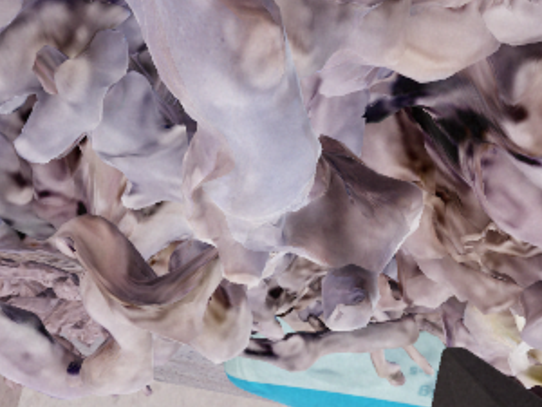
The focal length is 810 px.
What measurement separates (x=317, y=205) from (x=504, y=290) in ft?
0.785

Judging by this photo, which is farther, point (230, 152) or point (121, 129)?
point (121, 129)

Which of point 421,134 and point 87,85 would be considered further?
point 421,134

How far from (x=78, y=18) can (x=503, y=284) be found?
0.842 feet

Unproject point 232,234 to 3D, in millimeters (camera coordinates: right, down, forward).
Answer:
(-11, 9, 226)

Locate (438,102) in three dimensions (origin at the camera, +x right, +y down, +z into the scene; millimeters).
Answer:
(80, -49, 398)

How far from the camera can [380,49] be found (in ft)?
1.010

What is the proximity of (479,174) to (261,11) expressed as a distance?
229 mm

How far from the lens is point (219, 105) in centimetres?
16.5

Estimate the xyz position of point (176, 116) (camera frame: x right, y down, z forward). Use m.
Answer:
(-0.046, -0.042, 0.392)

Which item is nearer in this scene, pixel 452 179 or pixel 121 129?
pixel 121 129

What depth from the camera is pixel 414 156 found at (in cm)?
44.3

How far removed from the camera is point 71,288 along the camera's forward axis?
1.208 metres

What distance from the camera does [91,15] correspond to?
0.352m

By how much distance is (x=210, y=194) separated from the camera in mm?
204

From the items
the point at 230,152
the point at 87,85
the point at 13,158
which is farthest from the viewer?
the point at 13,158

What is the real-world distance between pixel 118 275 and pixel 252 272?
192mm

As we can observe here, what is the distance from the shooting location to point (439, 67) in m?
0.311

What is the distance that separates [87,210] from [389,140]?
251mm

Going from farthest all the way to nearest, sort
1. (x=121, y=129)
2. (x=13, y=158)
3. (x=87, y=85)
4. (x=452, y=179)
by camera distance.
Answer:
(x=13, y=158) > (x=452, y=179) > (x=121, y=129) > (x=87, y=85)

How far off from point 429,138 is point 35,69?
20.9 cm

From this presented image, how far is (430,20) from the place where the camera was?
299 mm

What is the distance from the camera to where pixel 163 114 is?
36.8 centimetres
